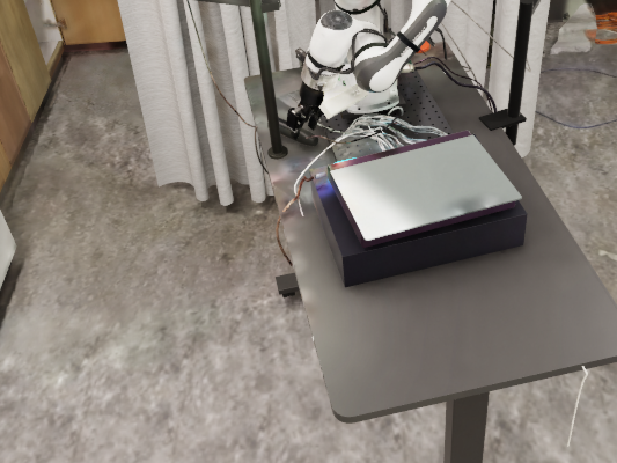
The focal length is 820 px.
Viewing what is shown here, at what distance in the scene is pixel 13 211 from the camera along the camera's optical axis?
130.53 inches

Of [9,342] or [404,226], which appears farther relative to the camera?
[9,342]

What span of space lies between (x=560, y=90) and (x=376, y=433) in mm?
1934

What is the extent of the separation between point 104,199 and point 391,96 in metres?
1.603

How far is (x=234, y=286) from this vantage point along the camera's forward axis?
2.921m

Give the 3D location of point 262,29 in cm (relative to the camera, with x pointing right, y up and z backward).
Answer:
(-10.4, 45.3, -183.7)

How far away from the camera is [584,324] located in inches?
62.36

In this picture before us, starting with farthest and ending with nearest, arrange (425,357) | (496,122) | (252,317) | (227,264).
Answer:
(227,264) → (252,317) → (496,122) → (425,357)

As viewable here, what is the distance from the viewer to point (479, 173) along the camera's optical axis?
173.3 centimetres

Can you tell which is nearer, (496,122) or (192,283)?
(496,122)

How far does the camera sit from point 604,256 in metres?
2.883

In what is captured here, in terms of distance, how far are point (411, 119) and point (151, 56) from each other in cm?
120.9

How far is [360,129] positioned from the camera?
207.5cm

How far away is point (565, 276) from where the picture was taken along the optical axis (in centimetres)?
168.1

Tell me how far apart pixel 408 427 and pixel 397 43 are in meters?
1.199

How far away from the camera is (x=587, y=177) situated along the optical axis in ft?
10.467

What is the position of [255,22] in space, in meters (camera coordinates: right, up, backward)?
(-0.119, 0.466, -1.826)
